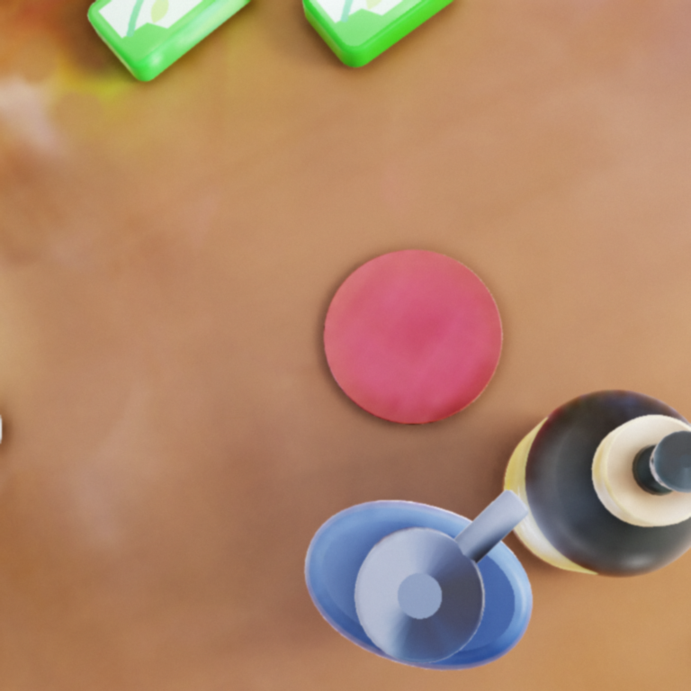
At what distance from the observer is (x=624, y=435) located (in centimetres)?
35.2

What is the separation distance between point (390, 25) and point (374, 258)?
12.4 cm

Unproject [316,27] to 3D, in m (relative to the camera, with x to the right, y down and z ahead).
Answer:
(-0.016, -0.174, 0.565)

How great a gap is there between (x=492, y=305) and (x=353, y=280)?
0.074m

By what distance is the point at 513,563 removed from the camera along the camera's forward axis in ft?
1.140

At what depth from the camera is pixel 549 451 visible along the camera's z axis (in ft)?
1.322

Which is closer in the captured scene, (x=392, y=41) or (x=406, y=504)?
(x=406, y=504)

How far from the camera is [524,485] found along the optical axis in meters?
0.418

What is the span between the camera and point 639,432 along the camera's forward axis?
1.153ft

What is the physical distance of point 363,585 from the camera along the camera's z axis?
279 mm

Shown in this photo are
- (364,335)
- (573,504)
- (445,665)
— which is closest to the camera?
(445,665)

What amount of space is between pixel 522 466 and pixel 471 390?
10.6 cm

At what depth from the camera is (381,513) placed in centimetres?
35.1

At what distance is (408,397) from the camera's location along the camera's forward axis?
52.9cm

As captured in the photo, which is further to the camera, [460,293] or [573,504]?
[460,293]

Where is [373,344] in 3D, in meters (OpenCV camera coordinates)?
(0.015, -0.001, 0.535)

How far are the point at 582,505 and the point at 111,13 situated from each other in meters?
0.366
